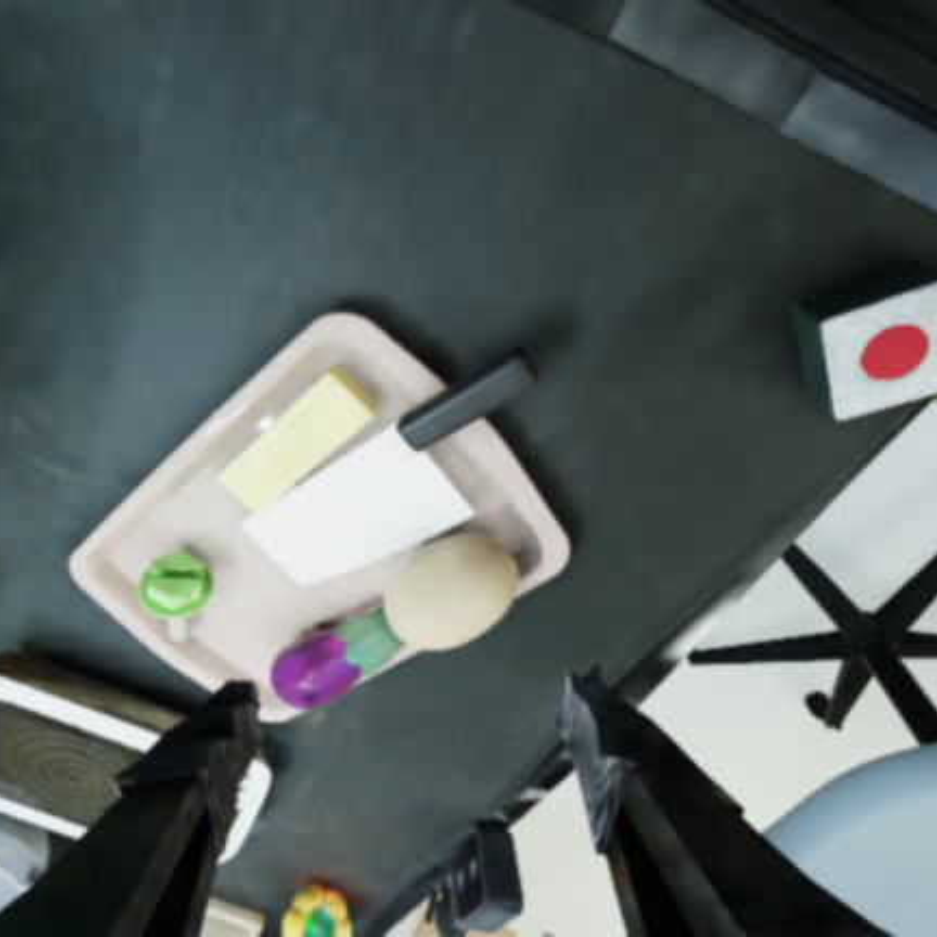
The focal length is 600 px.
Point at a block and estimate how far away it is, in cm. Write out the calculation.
Location: (892, 350)
Edges: (868, 275), (904, 401)
Span in the image = √((904 - 868)² + (401 - 275)²) = 131 px
Real span ≈ 4.2 cm
Distance = focal length × real span / span in the image = 600 × 4.2 / 131 = 19.2 cm
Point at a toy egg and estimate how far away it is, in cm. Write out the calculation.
Location: (465, 601)
Edges: (388, 624), (513, 561)
Span in the image = √((513 - 388)² + (624 - 561)²) = 140 px
Real span ≈ 6.0 cm
Distance = focal length × real span / span in the image = 600 × 6.0 / 140 = 25.7 cm
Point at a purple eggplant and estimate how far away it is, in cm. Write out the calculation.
Location: (313, 662)
Edges: (319, 631), (351, 687)
Span in the image = √((351 - 319)² + (687 - 631)²) = 64 px
Real span ≈ 3.1 cm
Distance = focal length × real span / span in the image = 600 × 3.1 / 64 = 29.1 cm
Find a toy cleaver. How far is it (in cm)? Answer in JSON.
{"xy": [371, 517], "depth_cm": 26.2}
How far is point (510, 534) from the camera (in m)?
0.268
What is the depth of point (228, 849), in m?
0.411
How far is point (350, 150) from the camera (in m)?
0.202
